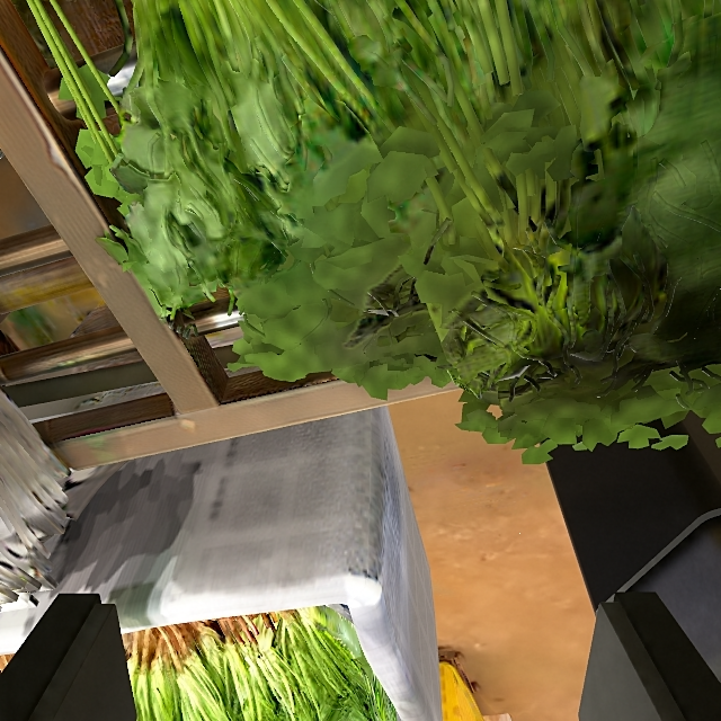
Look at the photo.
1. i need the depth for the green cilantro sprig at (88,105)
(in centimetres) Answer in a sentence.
The green cilantro sprig at (88,105) appears at a camera distance of 22.7 centimetres.
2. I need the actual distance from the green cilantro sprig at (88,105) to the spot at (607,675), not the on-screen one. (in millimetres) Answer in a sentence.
The straight-line distance between the green cilantro sprig at (88,105) and the spot at (607,675) is 251 millimetres.
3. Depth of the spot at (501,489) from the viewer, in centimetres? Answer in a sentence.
The range from the camera to the spot at (501,489) is 160.0 centimetres.
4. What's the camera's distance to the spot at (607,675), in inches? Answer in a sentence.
From the viewpoint of this photo, the spot at (607,675) is 3.5 inches away.
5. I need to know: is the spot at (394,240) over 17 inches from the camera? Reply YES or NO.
NO
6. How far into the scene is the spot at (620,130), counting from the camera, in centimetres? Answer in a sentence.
The camera sees the spot at (620,130) at a depth of 16.6 centimetres.
